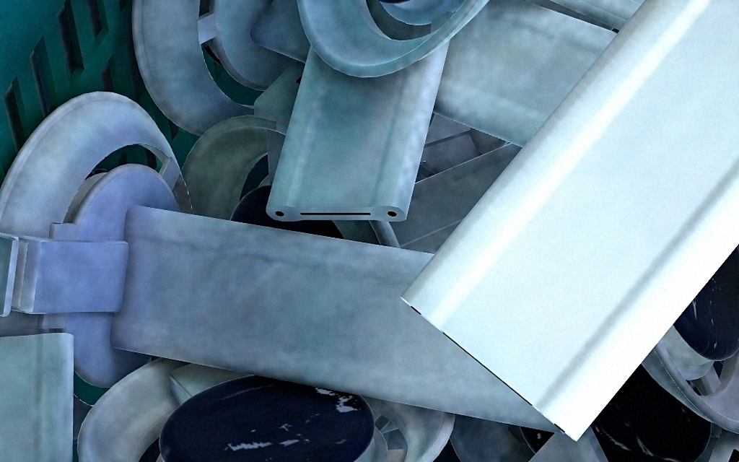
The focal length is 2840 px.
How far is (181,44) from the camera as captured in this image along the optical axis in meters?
1.054

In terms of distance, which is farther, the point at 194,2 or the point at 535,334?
the point at 194,2

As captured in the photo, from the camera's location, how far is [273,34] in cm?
106.6

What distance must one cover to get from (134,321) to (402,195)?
117mm

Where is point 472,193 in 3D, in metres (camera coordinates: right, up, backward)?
(0.041, 0.015, -1.131)

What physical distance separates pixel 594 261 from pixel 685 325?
35.4 centimetres

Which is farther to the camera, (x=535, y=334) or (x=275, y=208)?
(x=275, y=208)

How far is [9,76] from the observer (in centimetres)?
98.2

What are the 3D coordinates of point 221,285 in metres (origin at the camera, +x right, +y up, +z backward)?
(-0.053, -0.020, -1.017)

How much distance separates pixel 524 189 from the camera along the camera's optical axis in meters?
0.657

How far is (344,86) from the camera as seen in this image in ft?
3.353

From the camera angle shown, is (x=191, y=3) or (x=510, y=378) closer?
(x=510, y=378)

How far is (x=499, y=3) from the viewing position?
1030 mm

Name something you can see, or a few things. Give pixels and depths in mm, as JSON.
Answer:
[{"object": "lid fitting", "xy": [652, 110], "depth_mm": 658}]

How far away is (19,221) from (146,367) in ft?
0.254

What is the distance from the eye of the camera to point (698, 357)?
1.018 metres

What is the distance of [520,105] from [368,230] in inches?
3.33

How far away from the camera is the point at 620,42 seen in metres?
0.661
